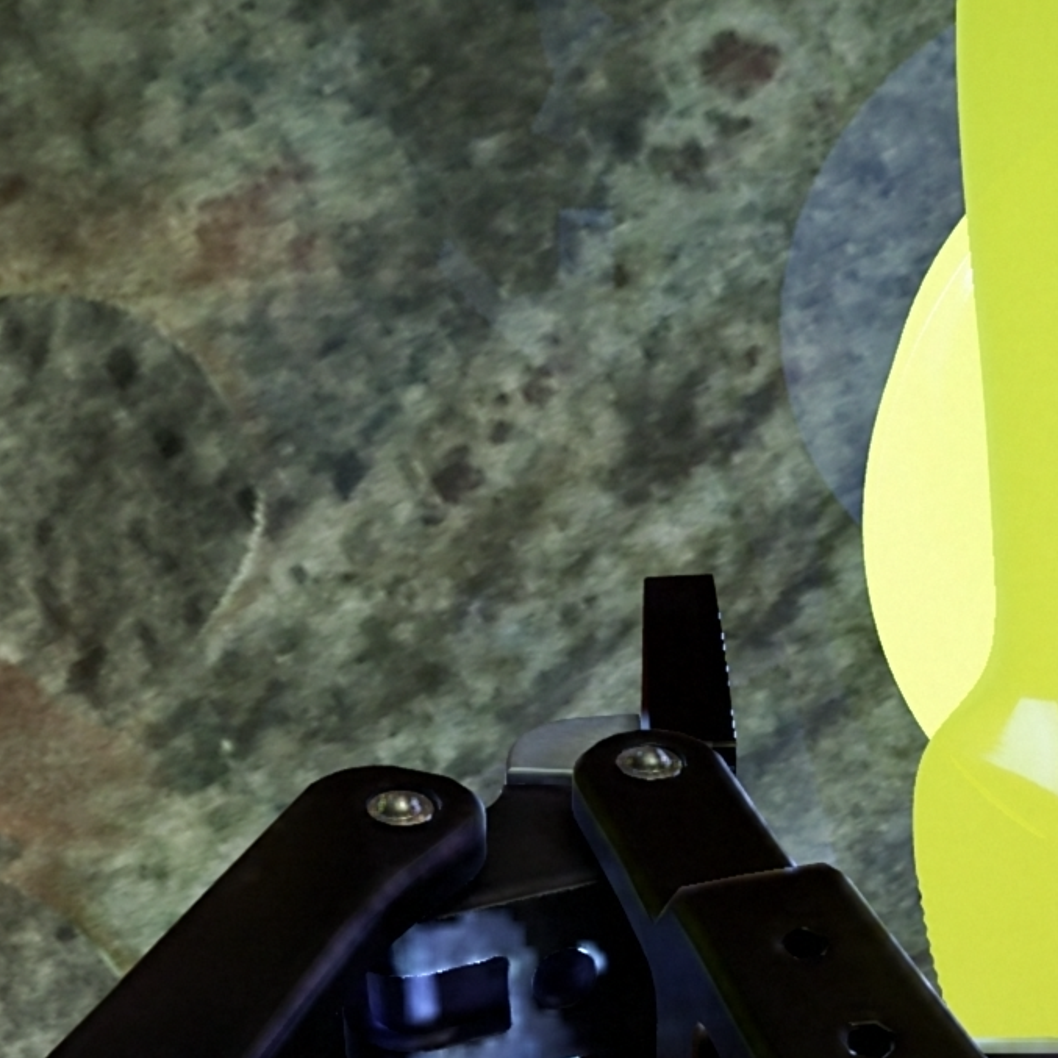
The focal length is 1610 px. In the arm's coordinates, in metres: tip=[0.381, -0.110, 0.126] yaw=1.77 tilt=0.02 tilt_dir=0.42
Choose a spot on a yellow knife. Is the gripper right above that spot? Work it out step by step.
Yellow knife: pixel (999, 818)
Where the gripper would land: (803, 414)
Gap right in the image ≈ 0.022 m
Gap up in the image ≈ -0.040 m
Image right, in the arm's axes = (cos(yaw), sin(yaw)) = (cos(1.77), sin(1.77)) = (-0.198, 0.980)
Image up, in the arm's axes = (-sin(yaw), cos(yaw)) = (-0.980, -0.198)
Move = gap right × image right + gap up × image up = 0.022 × (-0.198, 0.980) + (-0.040) × (-0.980, -0.198) = (0.035, 0.029) m
Goal = tip + move = (0.381, -0.110) + (0.035, 0.029) = (0.416, -0.081) m
Length of the move = √(0.035² + 0.029²) = 0.045 m
Lined up (within 0.02 m)? 0.045 ≥ 0.02, so no
